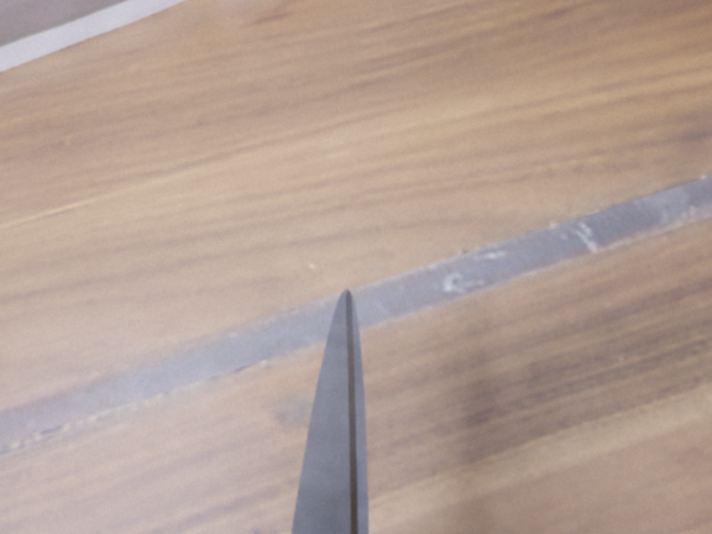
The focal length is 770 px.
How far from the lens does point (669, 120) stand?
0.36 meters

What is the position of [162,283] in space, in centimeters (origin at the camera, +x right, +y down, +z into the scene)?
(-8.2, 0.7, 32.2)

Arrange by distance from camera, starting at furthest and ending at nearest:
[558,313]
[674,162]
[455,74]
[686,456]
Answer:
[455,74] > [674,162] > [558,313] > [686,456]

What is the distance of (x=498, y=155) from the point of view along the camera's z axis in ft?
1.16

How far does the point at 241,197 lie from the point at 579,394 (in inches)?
6.52

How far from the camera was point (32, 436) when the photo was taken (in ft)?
0.95

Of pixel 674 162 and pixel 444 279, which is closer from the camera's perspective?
pixel 444 279

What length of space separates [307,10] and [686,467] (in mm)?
278

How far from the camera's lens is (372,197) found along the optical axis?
1.123ft

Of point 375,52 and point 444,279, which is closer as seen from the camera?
point 444,279

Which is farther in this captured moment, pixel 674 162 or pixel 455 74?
pixel 455 74

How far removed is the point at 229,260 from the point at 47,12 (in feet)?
0.51

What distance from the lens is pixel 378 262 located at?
0.33 metres

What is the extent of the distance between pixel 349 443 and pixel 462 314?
16.0 cm

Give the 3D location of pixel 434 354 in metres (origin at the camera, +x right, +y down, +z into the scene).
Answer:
(0.031, 0.035, 0.306)

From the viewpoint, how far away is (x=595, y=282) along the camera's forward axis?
32.1cm

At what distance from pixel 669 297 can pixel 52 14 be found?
0.31 m

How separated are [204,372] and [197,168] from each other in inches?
3.96

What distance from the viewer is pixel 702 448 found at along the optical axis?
288 mm

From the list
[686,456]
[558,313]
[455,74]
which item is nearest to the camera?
[686,456]

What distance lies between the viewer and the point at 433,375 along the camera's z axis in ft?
0.99

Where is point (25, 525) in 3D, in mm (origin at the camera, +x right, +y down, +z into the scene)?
(-121, 95, 274)

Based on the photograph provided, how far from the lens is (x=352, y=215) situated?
0.34 m
